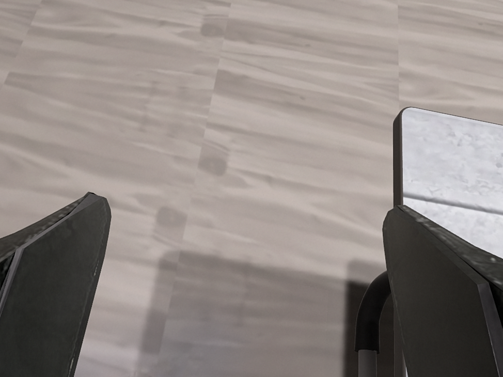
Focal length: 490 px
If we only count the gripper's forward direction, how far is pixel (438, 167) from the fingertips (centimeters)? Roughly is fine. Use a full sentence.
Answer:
Ignoring sideways offset, pixel (438, 167) is ahead of the fingertips along the gripper's axis by 16 centimeters.
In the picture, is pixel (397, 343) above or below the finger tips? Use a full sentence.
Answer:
Pixel (397, 343) appears below the finger tips in the picture.
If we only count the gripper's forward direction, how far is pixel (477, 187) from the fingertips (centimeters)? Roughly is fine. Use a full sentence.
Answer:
Ignoring sideways offset, pixel (477, 187) is ahead of the fingertips along the gripper's axis by 15 centimeters.
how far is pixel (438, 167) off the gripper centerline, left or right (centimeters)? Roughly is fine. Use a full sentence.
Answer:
The lateral shift required before the jaws line up with pixel (438, 167) is 15 centimeters right.
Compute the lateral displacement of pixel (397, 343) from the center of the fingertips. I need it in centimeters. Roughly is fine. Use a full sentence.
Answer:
In the left-right direction, pixel (397, 343) is displaced from the claw by 10 centimeters right.
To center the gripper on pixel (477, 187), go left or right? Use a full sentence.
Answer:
To bring the tool in line with pixel (477, 187), nudge it right.
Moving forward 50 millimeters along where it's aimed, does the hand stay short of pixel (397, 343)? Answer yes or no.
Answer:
no
